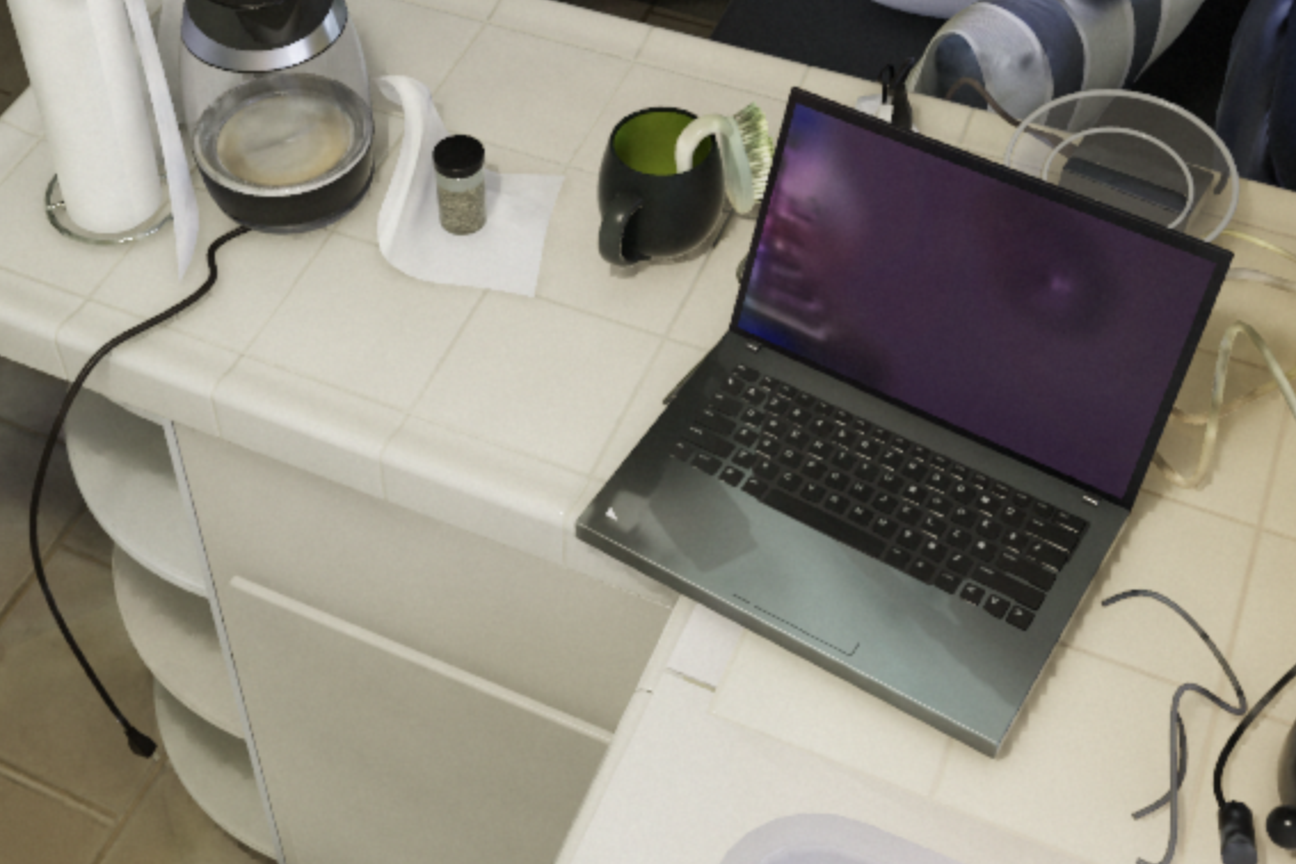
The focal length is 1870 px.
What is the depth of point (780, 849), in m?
1.201
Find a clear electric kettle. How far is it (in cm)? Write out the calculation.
Pixel: (270, 97)
Edges: (178, 76), (363, 56)
Size in the image = sqrt((363 - 178)**2 + (76 - 56)**2) = 186 px
Physical size ~ 15.2 cm
Depth = focal length * physical size / size in the image = 1870 * 15.2 / 186 = 152.8 cm
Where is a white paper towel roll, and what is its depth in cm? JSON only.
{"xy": [88, 19], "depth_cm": 146.8}
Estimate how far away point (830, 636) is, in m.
1.280
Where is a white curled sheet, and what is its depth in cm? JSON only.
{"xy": [410, 206], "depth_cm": 159.3}
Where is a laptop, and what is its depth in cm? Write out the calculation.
Pixel: (883, 371)
Edges: (786, 651), (1024, 174)
Size in the image = sqrt((1024 - 786)**2 + (651 - 174)**2) = 533 px
Physical size ~ 37.0 cm
Depth = focal length * physical size / size in the image = 1870 * 37.0 / 533 = 129.8 cm
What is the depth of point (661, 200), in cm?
149.3
